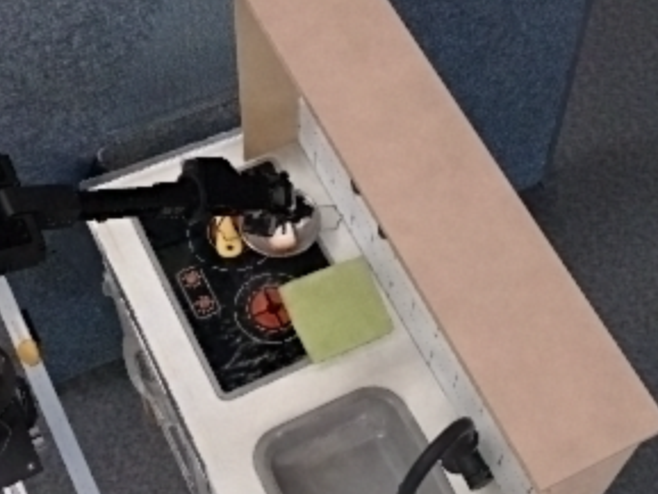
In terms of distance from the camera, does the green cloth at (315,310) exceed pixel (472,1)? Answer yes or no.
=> no
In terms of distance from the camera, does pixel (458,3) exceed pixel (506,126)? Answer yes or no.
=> no
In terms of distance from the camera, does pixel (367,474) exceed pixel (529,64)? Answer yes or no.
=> no
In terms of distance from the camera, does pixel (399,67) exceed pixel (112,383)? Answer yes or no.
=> no
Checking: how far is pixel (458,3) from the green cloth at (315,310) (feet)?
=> approx 2.0 feet
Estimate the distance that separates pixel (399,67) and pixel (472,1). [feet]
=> Around 2.6 feet.
